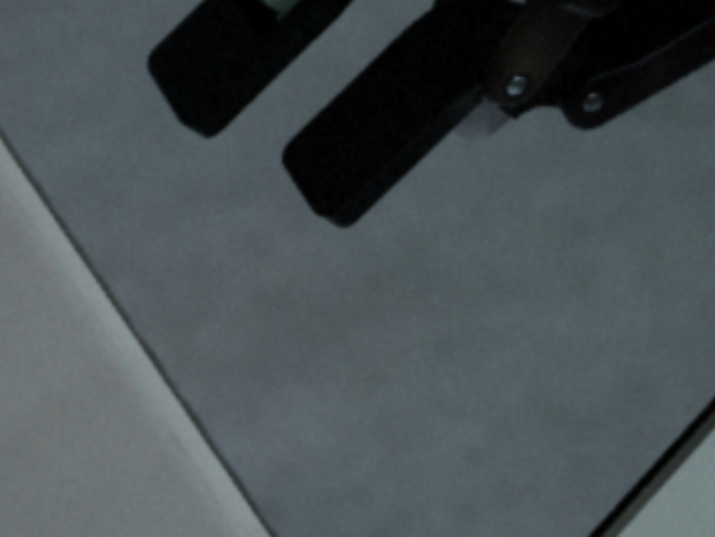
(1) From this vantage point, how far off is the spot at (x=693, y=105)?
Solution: 1203 mm
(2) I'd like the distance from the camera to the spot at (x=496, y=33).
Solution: 951 mm
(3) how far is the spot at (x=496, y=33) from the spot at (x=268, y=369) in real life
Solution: 212 mm
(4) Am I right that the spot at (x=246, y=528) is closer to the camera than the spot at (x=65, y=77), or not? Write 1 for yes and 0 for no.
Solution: 1
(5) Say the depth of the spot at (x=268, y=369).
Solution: 1147 mm
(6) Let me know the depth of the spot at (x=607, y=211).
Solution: 1179 mm
